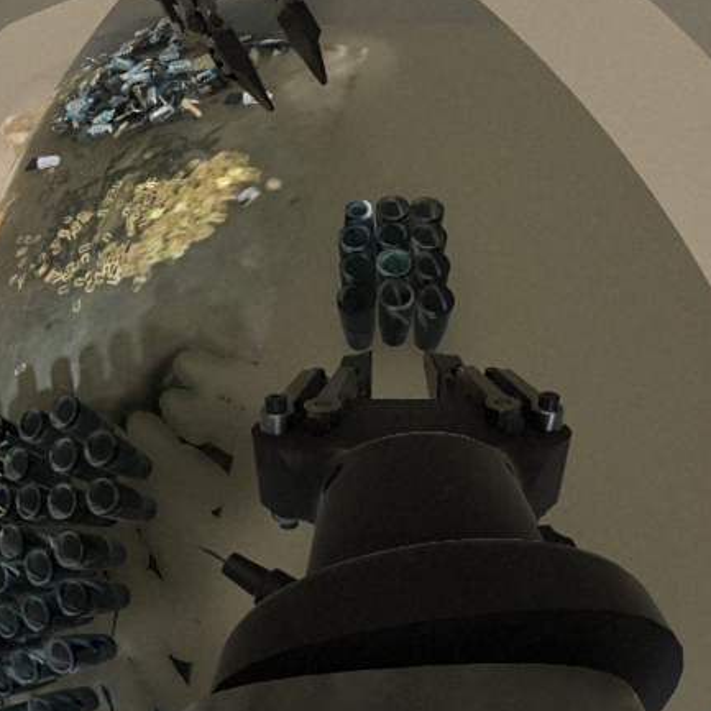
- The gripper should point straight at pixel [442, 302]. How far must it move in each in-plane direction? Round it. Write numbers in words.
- three centimetres right, two centimetres up
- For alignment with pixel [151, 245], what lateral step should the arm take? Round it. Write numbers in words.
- twenty-one centimetres left
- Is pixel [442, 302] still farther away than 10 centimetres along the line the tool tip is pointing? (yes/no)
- no
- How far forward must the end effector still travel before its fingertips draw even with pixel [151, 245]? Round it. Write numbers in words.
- thirteen centimetres
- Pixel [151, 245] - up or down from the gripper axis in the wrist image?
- up
